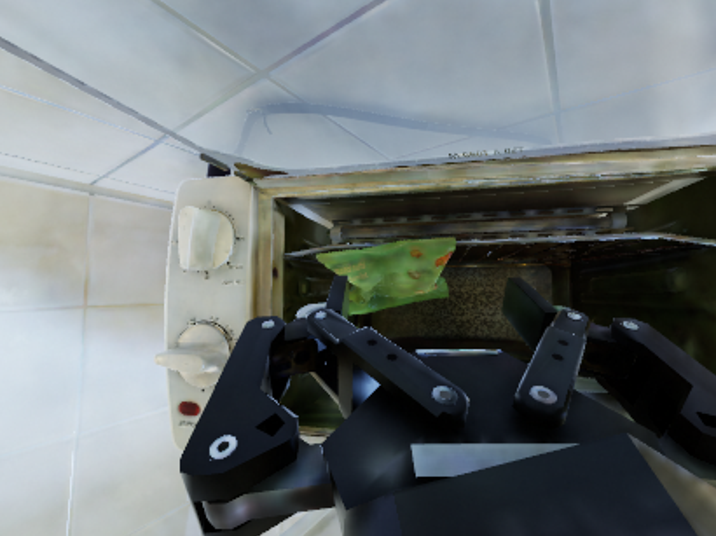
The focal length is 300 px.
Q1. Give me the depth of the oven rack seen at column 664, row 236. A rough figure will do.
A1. The oven rack seen at column 664, row 236 sits about 15 cm away.

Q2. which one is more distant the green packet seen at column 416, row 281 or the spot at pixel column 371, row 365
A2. The more distant is the green packet seen at column 416, row 281.

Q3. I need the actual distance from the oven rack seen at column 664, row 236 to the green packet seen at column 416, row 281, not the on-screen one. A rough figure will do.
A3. Best guess: 14 cm.

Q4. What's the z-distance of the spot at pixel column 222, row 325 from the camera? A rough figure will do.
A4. The spot at pixel column 222, row 325 sits about 20 cm away.

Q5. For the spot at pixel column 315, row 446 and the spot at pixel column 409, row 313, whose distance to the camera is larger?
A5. That would be the spot at pixel column 409, row 313.

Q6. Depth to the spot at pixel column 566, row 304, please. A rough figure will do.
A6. 33 cm or so.

